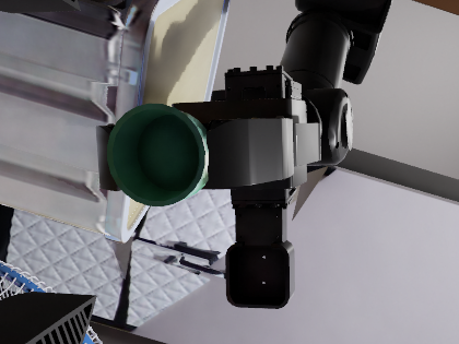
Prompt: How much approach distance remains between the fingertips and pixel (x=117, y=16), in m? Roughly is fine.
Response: 0.24 m or so.

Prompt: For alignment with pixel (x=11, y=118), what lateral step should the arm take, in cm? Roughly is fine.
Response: It's 22 cm left.

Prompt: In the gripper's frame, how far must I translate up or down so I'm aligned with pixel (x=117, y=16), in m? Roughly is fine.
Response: Move the gripper 0.11 m up.

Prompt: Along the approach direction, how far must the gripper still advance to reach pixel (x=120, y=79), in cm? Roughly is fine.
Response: Approx. 26 cm.

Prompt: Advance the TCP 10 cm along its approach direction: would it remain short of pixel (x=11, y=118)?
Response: yes

